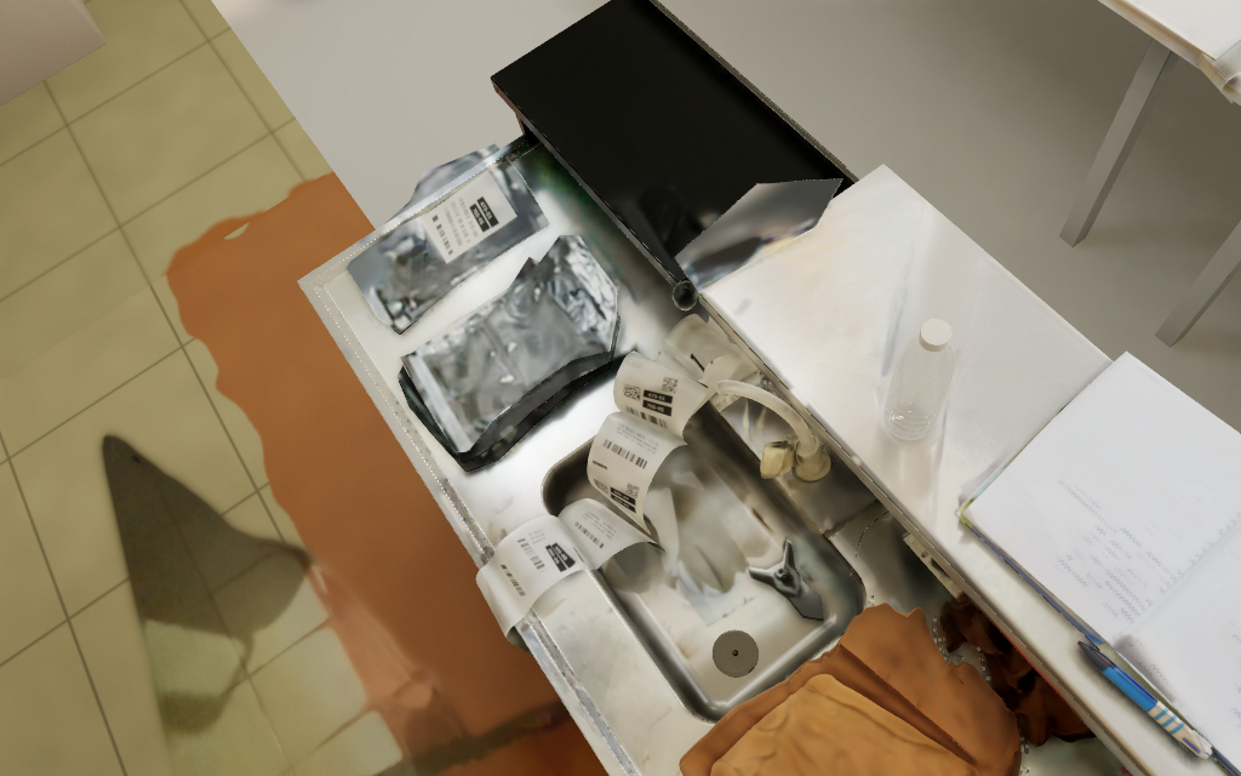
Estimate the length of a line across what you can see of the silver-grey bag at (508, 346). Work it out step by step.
Real size ≈ 36.6 cm
Edge pixels: (426, 406), (608, 276)
Size in pixels = √((608 - 426)² + (406 - 276)²) = 224 px
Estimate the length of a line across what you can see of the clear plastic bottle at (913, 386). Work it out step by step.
Real size ≈ 5.9 cm
Edge pixels: (892, 379), (945, 397)
Size in pixels = √((945 - 892)² + (397 - 379)²) = 56 px
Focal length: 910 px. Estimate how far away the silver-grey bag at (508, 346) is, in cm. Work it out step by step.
Distance from the camera = focal length × real size / size in pixels = 910 × 36.6 / 224 = 148.7 cm
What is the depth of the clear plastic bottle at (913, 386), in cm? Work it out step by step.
Distance from the camera = focal length × real size / size in pixels = 910 × 5.9 / 56 = 95.9 cm
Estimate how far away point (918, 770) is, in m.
1.030
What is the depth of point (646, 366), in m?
1.337
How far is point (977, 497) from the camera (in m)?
1.038
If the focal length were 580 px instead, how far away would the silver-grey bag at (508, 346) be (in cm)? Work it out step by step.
Distance from the camera = focal length × real size / size in pixels = 580 × 36.6 / 224 = 94.8 cm
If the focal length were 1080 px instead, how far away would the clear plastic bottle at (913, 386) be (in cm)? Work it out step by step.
Distance from the camera = focal length × real size / size in pixels = 1080 × 5.9 / 56 = 113.8 cm
